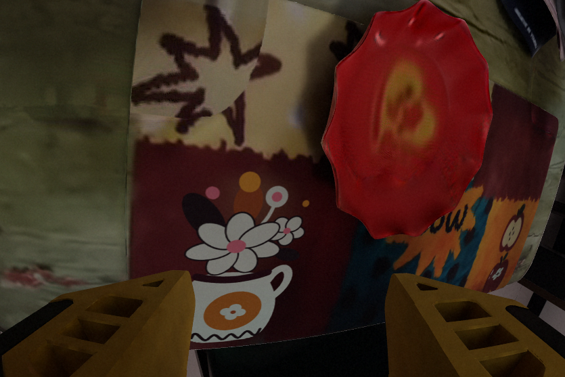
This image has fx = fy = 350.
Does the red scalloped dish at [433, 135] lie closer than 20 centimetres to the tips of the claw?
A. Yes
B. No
B
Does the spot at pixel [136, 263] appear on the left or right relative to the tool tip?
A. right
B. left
B
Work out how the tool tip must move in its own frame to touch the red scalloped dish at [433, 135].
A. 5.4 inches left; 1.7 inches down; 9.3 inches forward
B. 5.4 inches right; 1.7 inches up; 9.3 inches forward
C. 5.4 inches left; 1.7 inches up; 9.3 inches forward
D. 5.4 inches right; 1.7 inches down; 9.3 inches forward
D
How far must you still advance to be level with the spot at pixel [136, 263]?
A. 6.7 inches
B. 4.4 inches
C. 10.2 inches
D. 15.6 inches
B
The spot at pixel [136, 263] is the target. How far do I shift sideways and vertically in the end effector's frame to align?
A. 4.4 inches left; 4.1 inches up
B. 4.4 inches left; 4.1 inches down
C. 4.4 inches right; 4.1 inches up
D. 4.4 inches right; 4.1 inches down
B
